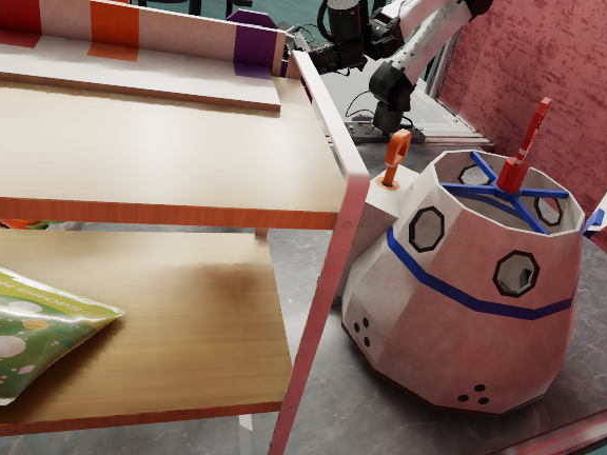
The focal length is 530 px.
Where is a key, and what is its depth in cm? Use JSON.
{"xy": [396, 142], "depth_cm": 62.7}
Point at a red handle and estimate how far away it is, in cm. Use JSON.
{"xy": [509, 175], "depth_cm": 58.5}
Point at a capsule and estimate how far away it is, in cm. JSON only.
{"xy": [501, 336], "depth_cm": 55.9}
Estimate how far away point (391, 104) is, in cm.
114.1
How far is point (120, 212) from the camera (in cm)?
26.0
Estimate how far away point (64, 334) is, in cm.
36.3
